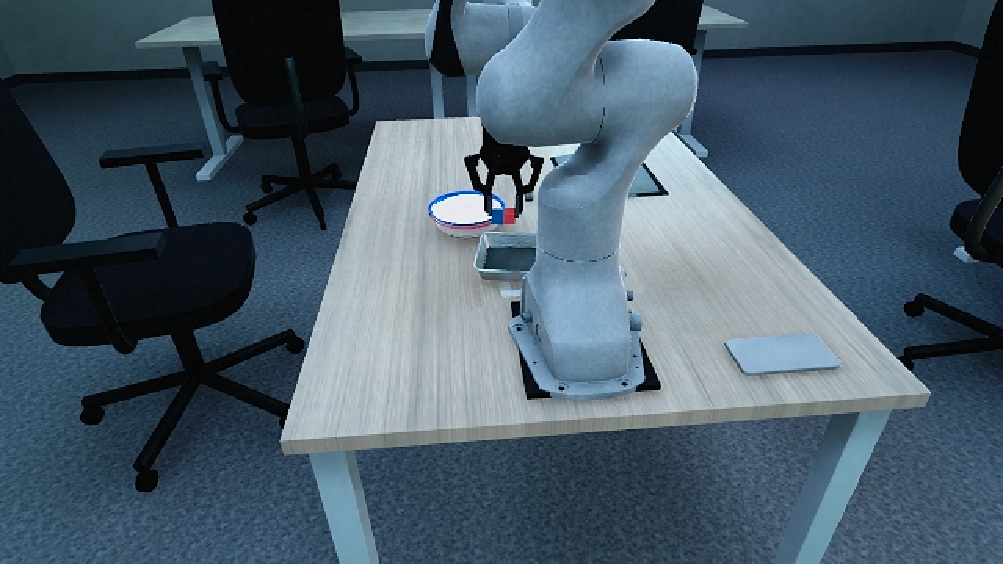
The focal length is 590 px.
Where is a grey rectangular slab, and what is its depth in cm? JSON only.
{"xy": [781, 359], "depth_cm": 78.4}
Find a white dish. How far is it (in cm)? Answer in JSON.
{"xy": [485, 229], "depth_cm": 107.9}
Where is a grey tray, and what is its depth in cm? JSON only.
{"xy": [525, 237], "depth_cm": 104.9}
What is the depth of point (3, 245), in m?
1.264
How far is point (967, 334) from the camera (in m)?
2.009
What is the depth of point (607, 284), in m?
0.754
